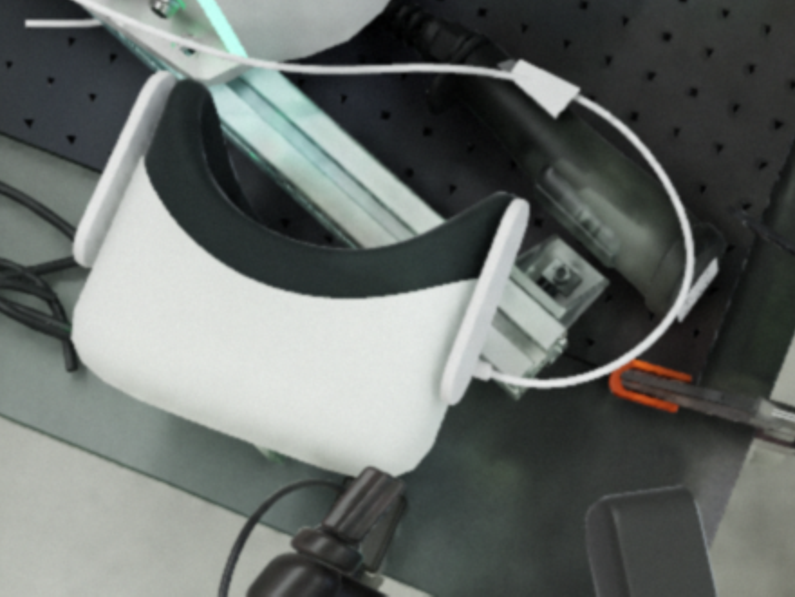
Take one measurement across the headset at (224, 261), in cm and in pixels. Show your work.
Actual span ≈ 20.0 cm
Opposite edges: (85, 211), (480, 354)
Span in the image = sqrt((480 - 85)^2 + (354 - 211)^2) = 420 px
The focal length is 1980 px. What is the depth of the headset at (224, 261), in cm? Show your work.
Depth = focal length * actual span / span in the image = 1980 * 20.0 / 420 = 94.3 cm
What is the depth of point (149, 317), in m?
0.908
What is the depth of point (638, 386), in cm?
103.7
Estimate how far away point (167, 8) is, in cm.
101.6
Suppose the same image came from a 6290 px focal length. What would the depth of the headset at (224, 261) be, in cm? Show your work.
Depth = focal length * actual span / span in the image = 6290 * 20.0 / 420 = 299.5 cm
